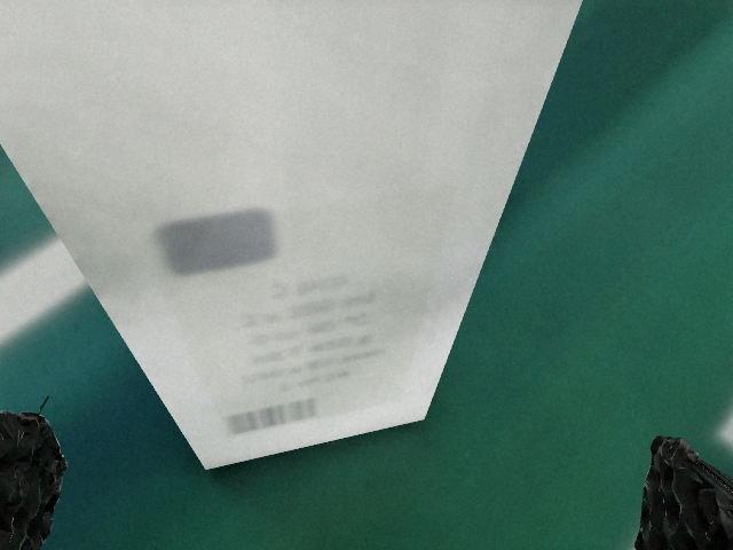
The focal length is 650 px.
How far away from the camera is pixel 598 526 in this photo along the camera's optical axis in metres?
0.241

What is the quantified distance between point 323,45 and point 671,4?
390mm

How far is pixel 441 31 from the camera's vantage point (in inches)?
3.74

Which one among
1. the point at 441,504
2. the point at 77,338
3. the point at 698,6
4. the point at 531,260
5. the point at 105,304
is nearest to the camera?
the point at 105,304

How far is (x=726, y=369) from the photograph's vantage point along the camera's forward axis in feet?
0.906

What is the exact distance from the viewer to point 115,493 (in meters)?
0.240

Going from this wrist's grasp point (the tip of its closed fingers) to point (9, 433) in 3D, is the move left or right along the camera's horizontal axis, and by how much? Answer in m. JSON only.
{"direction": "left", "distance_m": 0.045}

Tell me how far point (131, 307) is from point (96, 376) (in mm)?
143

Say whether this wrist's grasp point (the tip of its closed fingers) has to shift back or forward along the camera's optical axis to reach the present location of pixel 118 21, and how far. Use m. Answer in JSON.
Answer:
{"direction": "back", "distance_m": 0.019}

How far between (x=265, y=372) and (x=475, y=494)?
0.357 ft

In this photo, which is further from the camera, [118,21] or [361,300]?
[361,300]

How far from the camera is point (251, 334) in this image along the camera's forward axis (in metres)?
0.161

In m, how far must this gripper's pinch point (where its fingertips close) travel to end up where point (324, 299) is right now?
0.060

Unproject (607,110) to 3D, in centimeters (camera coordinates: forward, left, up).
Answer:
(35.2, -13.1, 8.9)

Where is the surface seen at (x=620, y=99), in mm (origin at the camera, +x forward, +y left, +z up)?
(357, -139, 97)

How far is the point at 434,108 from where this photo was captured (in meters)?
0.108

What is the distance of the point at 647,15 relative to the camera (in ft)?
1.296

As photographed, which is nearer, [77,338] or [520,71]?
[520,71]

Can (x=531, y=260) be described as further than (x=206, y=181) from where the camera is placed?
Yes

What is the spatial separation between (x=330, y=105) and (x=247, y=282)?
2.03 inches

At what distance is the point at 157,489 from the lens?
24.1 centimetres

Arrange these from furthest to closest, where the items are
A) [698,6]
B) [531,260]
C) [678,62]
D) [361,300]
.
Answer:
1. [698,6]
2. [678,62]
3. [531,260]
4. [361,300]

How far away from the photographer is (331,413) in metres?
0.226

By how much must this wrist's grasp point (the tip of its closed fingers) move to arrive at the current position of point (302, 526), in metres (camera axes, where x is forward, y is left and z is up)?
(0.137, 0.020, -0.064)

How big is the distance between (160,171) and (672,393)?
0.784 feet

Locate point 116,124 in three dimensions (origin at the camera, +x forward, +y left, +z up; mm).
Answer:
(95, 37, 22)

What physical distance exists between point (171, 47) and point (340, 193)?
0.144 ft
